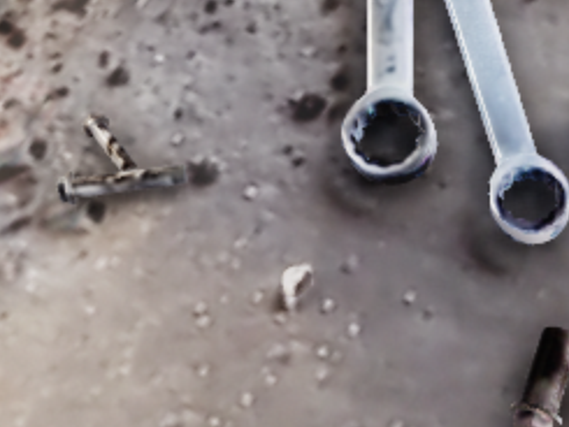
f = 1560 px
Tell me the distance from the viewpoint to the bolt at 553,346. Tell me briefly. Approximately 0.427 m.
Quick one: depth of the large silver wrench at 509,128? Tell me briefly. The depth is 0.464 m.
Distance of pixel 509,258 from the lens? Tell me briefly. Close to 0.454 m.
Let me know the depth of pixel 372,1. Tell me briefly. Estimated at 0.489 m.
Camera distance of pixel 205,8? Tell me briefly. Estimated at 0.511 m.
